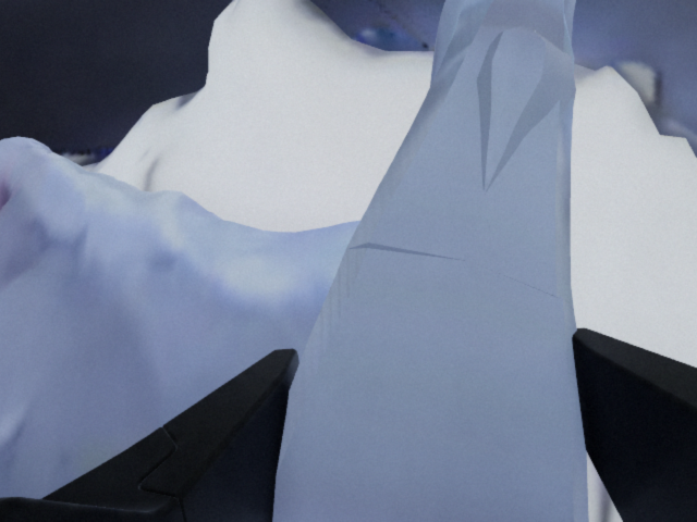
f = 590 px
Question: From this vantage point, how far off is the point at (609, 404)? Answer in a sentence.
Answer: The image puts the point at (609, 404) at a depth of 9cm.

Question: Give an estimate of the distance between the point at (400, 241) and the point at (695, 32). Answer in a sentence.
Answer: In the real scene, the point at (400, 241) and the point at (695, 32) are separated by 23cm, point to point.

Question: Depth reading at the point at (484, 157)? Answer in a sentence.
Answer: The depth of the point at (484, 157) is 10cm.

